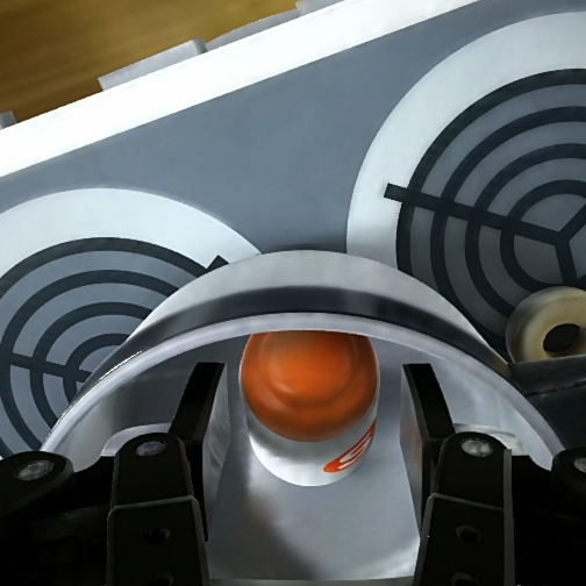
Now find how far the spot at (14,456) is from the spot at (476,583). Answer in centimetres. 7.7 centimetres
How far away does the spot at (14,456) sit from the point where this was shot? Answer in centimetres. 11.3 centimetres
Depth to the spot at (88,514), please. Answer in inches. 4.3 inches
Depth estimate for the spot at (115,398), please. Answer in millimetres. 188 millimetres
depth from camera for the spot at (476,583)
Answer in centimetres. 7.7 centimetres
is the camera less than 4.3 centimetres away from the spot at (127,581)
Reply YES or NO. NO
